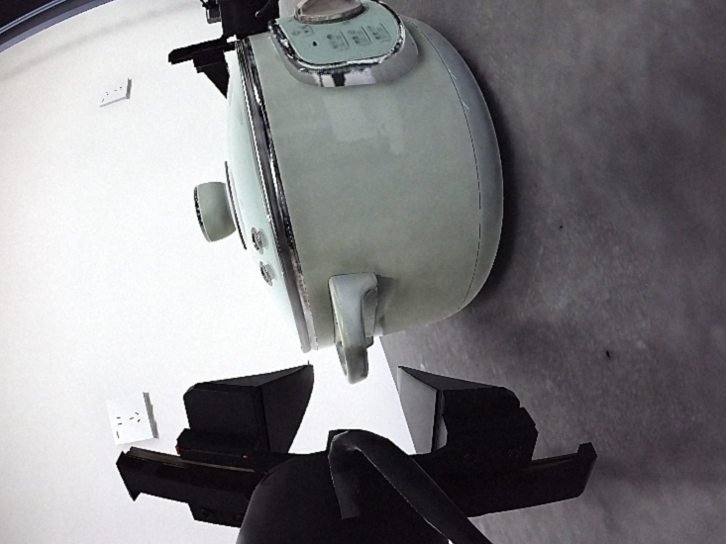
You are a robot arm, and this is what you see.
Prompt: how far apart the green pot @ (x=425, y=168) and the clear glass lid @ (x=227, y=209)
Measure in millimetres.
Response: Roughly 148 millimetres.

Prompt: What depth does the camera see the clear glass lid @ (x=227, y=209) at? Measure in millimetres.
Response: Roughly 252 millimetres.

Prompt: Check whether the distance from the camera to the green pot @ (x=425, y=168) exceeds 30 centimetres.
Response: No.

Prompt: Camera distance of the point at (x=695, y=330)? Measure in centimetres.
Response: Roughly 10.8 centimetres.

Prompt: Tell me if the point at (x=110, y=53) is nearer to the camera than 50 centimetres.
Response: No.

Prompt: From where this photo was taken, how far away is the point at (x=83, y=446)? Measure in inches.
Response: Roughly 20.9 inches.

